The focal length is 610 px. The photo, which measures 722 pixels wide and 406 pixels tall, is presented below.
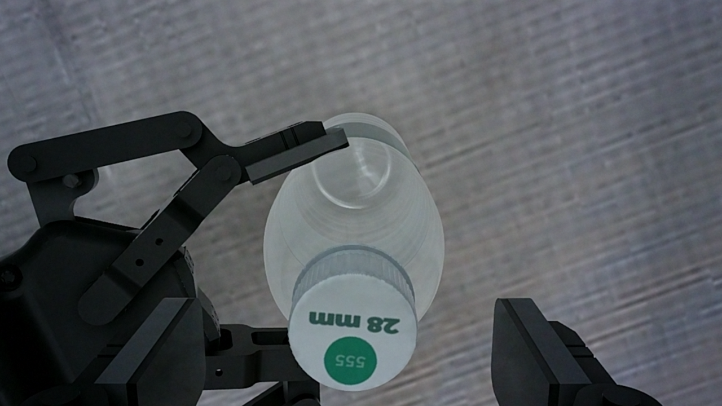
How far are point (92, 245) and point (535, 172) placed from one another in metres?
0.251

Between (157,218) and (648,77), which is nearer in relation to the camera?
(157,218)

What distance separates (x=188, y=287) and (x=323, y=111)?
16.8cm

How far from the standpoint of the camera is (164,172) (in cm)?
35.7

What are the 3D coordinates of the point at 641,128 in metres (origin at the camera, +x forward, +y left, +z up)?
(0.353, -0.163, 0.043)

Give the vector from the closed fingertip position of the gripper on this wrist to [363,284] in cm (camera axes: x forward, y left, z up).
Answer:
(0.7, -0.3, 1.1)

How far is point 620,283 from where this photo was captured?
1.228ft

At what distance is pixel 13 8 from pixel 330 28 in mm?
175

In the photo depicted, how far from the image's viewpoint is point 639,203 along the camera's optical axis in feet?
1.191

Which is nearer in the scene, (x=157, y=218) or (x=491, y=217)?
(x=157, y=218)

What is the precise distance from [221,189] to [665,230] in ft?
0.928

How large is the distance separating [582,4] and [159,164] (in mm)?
257

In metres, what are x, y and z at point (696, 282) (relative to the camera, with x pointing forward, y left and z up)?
(0.375, -0.206, -0.049)

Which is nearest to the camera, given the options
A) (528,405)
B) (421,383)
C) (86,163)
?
(528,405)

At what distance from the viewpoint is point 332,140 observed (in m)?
0.213

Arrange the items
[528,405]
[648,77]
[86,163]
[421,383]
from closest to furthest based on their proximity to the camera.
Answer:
1. [528,405]
2. [86,163]
3. [648,77]
4. [421,383]

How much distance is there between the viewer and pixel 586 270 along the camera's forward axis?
372 millimetres

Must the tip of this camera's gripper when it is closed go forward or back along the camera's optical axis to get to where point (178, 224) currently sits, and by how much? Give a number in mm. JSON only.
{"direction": "forward", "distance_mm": 66}

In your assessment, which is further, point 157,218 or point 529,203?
point 529,203

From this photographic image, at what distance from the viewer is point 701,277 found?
0.374 metres

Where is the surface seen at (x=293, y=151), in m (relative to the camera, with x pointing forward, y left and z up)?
(0.210, 0.023, 0.018)

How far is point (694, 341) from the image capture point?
0.384 metres

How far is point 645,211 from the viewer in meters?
0.364

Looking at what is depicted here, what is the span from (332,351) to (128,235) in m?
0.097

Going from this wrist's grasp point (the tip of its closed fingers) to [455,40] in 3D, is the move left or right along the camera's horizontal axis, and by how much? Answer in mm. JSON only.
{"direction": "right", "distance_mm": 56}

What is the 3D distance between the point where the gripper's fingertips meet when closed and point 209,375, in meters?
0.094

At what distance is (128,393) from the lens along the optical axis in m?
0.094
